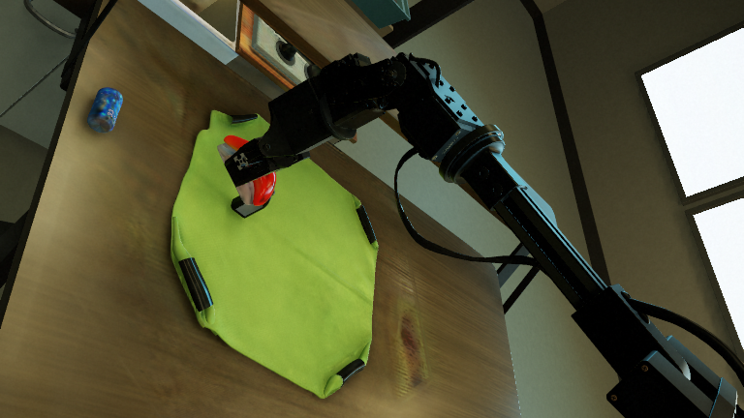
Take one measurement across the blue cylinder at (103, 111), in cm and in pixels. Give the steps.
Physical size ≈ 4.1 cm
Endpoints: (97, 131), (112, 88)
Apparent size = √((112 - 97)² + (131 - 88)²) = 46 px
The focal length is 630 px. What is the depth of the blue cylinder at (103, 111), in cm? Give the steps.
Depth = focal length × physical size / apparent size = 630 × 4.1 / 46 = 56.2 cm
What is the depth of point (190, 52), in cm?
68.1
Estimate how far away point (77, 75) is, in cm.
54.8
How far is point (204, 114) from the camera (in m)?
0.662
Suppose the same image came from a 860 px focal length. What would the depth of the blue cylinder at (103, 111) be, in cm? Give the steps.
Depth = focal length × physical size / apparent size = 860 × 4.1 / 46 = 76.7 cm
